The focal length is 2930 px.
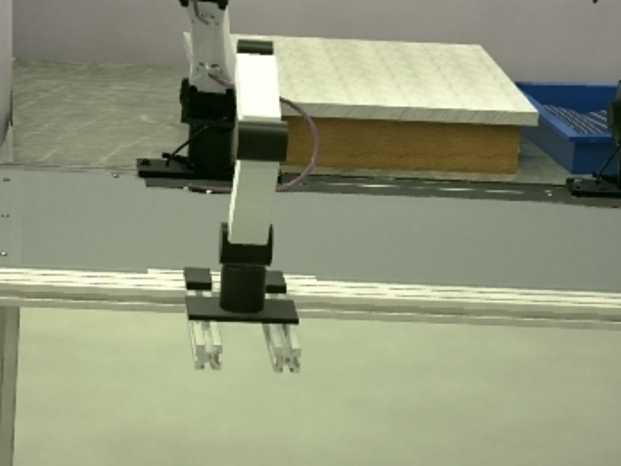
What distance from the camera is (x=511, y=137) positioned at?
4216mm

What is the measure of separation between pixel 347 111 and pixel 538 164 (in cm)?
32.7

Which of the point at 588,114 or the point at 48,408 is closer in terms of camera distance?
the point at 588,114

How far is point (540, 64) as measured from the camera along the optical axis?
191.77 inches

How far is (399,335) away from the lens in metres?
6.057

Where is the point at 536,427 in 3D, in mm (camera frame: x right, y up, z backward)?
(427, -368, -5533)

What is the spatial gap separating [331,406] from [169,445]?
0.411 meters

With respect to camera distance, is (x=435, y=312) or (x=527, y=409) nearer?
(x=435, y=312)

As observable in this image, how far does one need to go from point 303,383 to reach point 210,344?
2351 mm

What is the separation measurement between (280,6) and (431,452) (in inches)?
38.76

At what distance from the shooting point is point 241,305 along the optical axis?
3.424 metres

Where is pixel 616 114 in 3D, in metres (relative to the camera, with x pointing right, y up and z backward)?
(0.430, 0.166, -4.113)

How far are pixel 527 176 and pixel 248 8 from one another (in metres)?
0.769

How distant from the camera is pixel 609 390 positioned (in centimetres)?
579.0

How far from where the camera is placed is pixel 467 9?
15.868 ft

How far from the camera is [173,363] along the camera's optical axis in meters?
5.764

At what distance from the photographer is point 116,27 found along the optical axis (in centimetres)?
479.2

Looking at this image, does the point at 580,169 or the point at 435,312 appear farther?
the point at 580,169

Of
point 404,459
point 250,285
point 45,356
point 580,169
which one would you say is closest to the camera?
point 250,285

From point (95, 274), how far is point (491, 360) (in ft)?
8.045

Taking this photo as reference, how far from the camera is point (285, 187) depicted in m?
3.989

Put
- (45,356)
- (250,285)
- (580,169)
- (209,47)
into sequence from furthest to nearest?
(45,356), (580,169), (209,47), (250,285)

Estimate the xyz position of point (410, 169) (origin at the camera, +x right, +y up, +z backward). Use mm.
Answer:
(143, 91, -4210)
